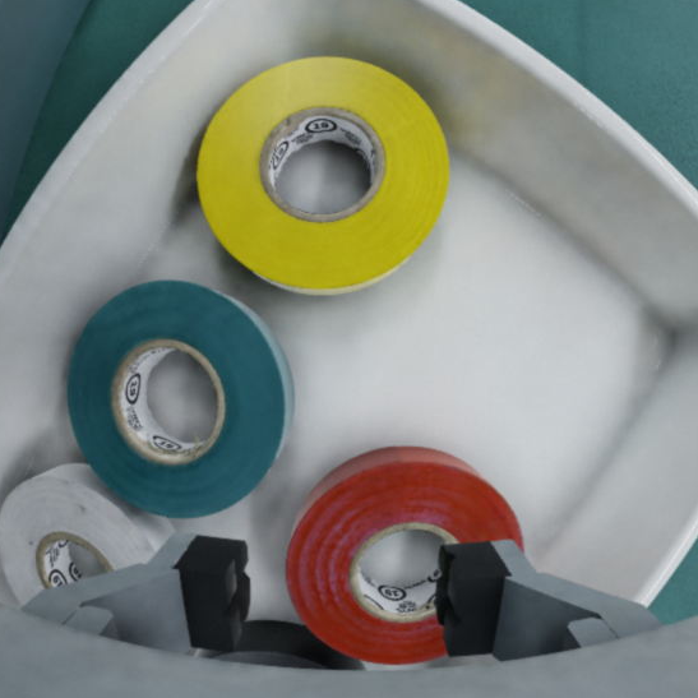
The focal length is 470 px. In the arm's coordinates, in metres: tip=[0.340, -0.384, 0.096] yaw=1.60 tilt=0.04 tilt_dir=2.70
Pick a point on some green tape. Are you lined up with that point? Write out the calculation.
Green tape: at (257, 416)
Spot straight below the gripper: (343, 505)
Offset right in the picture ~ -0.024 m
Offset up in the picture ~ 0.026 m
Picture right, in the arm's axes = (cos(yaw), sin(yaw)) = (cos(1.60), sin(1.60)) = (-0.029, 1.000)
Picture up, in the arm's axes = (-sin(yaw), cos(yaw)) = (-1.000, -0.029)
Move = offset right * picture right + offset up * picture up = -0.024 * (-0.029, 1.000) + 0.026 * (-1.000, -0.029) = (-0.025, -0.025) m
Goal = tip + move = (0.340, -0.384) + (-0.025, -0.025) = (0.315, -0.409) m
Distance to move = sqrt((-0.025)**2 + (-0.025)**2) = 0.035 m
Lined up (within 0.02 m)? 0.035 >= 0.02, so no
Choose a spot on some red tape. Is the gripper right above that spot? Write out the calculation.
Red tape: at (415, 491)
Spot straight below the gripper: (343, 505)
Offset right in the picture ~ 0.021 m
Offset up in the picture ~ 0.004 m
Picture right, in the arm's axes = (cos(yaw), sin(yaw)) = (cos(1.60), sin(1.60)) = (-0.029, 1.000)
Picture up, in the arm's axes = (-sin(yaw), cos(yaw)) = (-1.000, -0.029)
Move = offset right * picture right + offset up * picture up = 0.021 * (-0.029, 1.000) + 0.004 * (-1.000, -0.029) = (-0.005, 0.021) m
Goal = tip + move = (0.340, -0.384) + (-0.005, 0.021) = (0.335, -0.363) m
Distance to move = sqrt((-0.005)**2 + 0.021**2) = 0.022 m
Lined up (within 0.02 m)? 0.022 >= 0.02, so no
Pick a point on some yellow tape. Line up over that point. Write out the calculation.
Yellow tape: at (253, 169)
Spot straight below the gripper: (343, 505)
Offset right in the picture ~ -0.028 m
Offset up in the picture ~ 0.097 m
Picture right, in the arm's axes = (cos(yaw), sin(yaw)) = (cos(1.60), sin(1.60)) = (-0.029, 1.000)
Picture up, in the arm's axes = (-sin(yaw), cos(yaw)) = (-1.000, -0.029)
Move = offset right * picture right + offset up * picture up = -0.028 * (-0.029, 1.000) + 0.097 * (-1.000, -0.029) = (-0.096, -0.031) m
Goal = tip + move = (0.340, -0.384) + (-0.096, -0.031) = (0.244, -0.415) m
Distance to move = sqrt((-0.096)**2 + (-0.031)**2) = 0.101 m
Lined up to begin with (within 0.02 m)? 0.101 >= 0.02, so no
